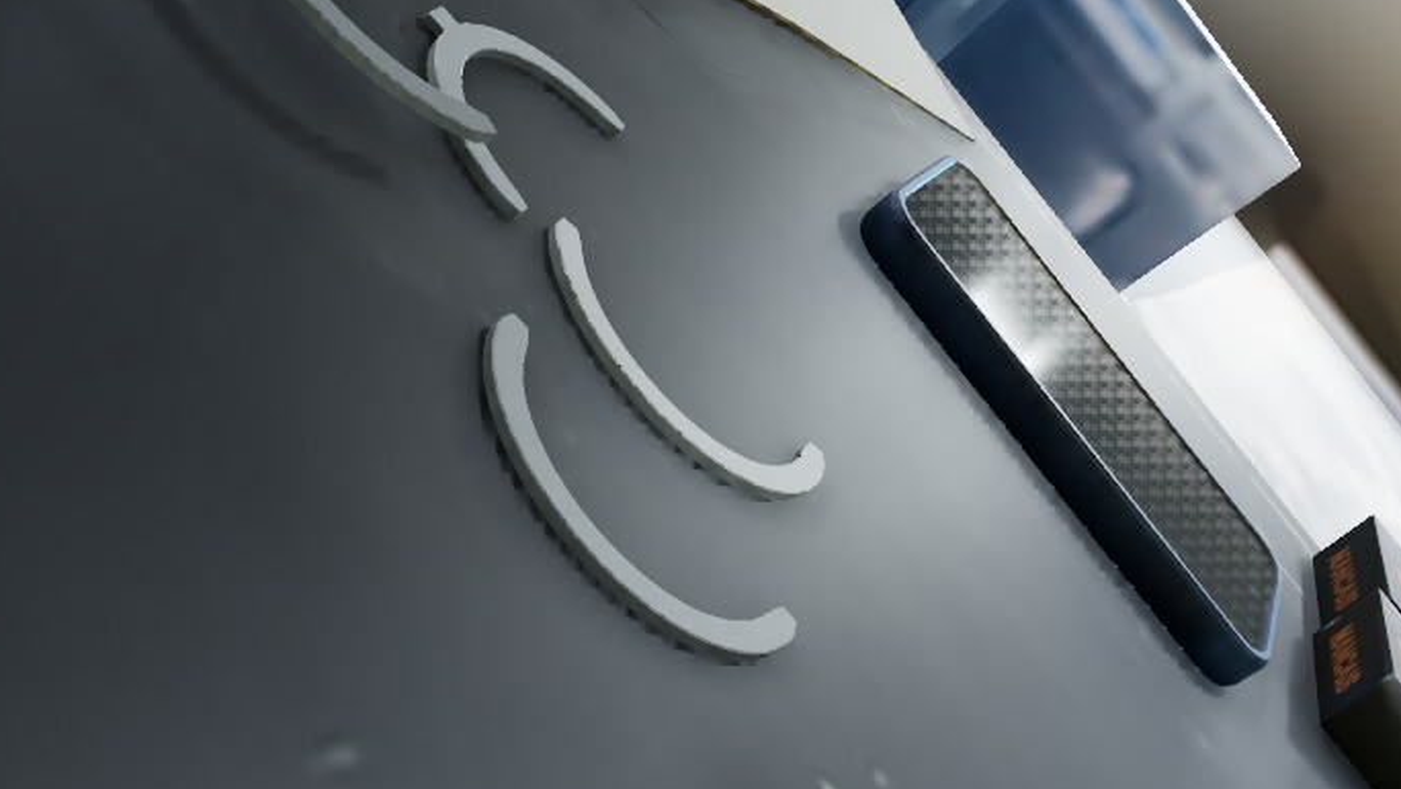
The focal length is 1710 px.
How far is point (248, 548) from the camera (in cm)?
20.3
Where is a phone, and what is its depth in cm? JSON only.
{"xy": [982, 259], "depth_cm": 46.2}
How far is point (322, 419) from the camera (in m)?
0.23
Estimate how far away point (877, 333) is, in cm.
41.3
